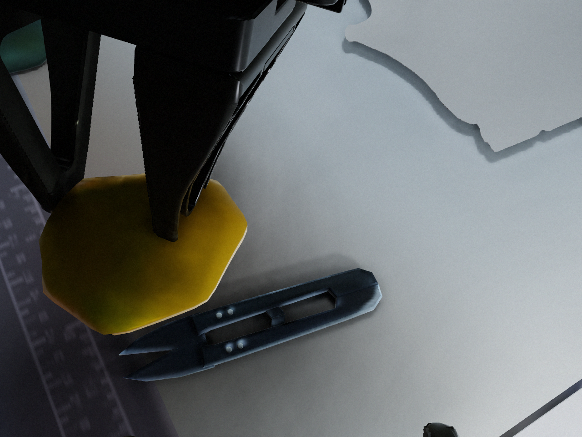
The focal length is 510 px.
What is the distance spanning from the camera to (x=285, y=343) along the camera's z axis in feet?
0.737

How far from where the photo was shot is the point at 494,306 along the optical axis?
23.9 centimetres

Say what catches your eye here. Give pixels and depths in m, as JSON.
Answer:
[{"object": "black thread snips", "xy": [181, 360], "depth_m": 0.215}]

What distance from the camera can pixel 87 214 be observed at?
0.144m

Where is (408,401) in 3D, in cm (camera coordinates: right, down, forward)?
(5.0, 7.8, 21.8)

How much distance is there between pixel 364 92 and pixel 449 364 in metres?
0.152

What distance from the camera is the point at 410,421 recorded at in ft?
0.704

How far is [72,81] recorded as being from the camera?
0.478ft

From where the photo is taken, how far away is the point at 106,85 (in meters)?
0.277

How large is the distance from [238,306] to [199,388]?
37 millimetres

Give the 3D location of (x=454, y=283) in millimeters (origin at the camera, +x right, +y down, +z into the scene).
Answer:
(77, 31, 243)

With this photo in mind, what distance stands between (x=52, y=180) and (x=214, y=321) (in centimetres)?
10.2

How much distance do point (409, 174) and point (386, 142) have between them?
2.2 centimetres

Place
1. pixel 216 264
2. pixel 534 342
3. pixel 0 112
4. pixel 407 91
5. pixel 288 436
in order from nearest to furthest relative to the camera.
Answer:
pixel 0 112, pixel 216 264, pixel 288 436, pixel 534 342, pixel 407 91

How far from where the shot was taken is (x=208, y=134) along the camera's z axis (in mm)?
99

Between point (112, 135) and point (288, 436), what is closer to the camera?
point (288, 436)

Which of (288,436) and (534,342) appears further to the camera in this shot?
(534,342)

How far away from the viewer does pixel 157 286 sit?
14.2cm
